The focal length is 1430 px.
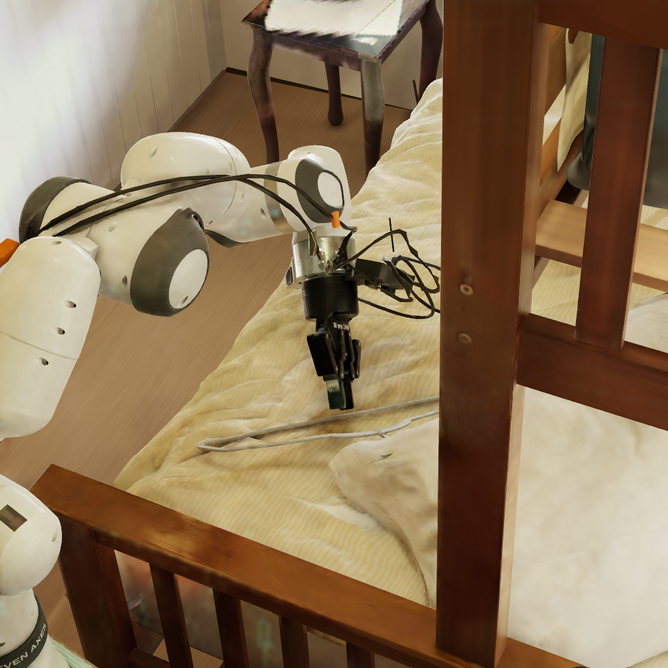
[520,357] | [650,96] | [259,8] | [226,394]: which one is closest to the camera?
[650,96]

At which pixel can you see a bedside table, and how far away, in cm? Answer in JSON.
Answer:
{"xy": [336, 29], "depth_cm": 336.0}

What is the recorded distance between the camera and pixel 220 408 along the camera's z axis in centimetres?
206.6

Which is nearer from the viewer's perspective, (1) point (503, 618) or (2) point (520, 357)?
(2) point (520, 357)

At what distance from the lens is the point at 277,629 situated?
191.7cm

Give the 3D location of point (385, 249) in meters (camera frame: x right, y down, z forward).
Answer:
(0.082, -0.133, 2.254)

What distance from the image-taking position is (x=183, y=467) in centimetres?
197.1

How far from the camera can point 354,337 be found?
6.909 feet

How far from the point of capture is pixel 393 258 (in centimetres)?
191.9

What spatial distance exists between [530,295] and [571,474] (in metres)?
0.526

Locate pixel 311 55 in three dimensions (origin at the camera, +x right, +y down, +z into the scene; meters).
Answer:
(-0.053, -0.660, 3.401)

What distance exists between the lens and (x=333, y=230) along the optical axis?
1927 millimetres

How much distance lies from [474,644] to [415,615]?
3.91 inches

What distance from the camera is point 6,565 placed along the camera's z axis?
4.607 ft

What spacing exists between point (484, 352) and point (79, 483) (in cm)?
74.5

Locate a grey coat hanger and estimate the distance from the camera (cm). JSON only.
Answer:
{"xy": [406, 423], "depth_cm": 194.8}

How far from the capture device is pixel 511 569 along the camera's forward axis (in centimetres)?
153.4

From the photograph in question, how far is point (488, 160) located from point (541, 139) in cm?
4.6

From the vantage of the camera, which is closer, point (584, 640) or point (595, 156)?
point (595, 156)
